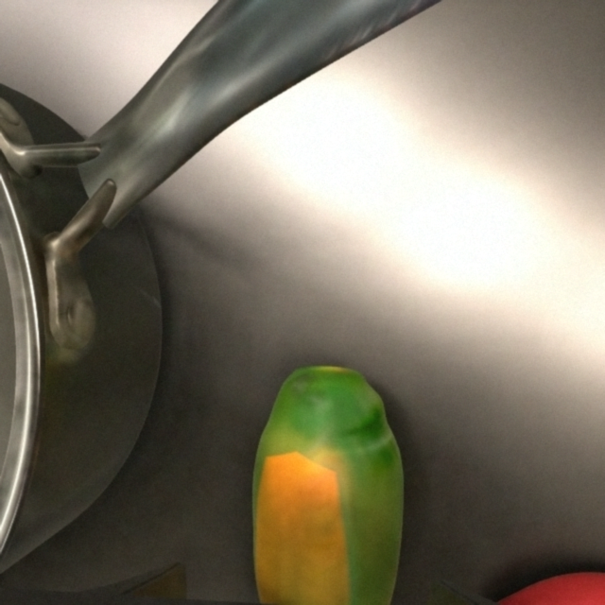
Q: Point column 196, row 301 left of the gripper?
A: Yes
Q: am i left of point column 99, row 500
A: No
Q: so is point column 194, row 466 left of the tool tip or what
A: Yes
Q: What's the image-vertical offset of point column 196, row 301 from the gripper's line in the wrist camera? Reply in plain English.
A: In the wrist view, the vertical jog that puts the tool tip in line with point column 196, row 301 is 5.1 cm up.
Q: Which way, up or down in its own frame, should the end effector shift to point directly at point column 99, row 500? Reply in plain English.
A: In the end effector's frame, the vertical direction toward point column 99, row 500 is down.
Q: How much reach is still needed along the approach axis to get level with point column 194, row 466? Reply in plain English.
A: Only counting the approach direction, point column 194, row 466 is forward of the fingertip plane by 4.6 cm.
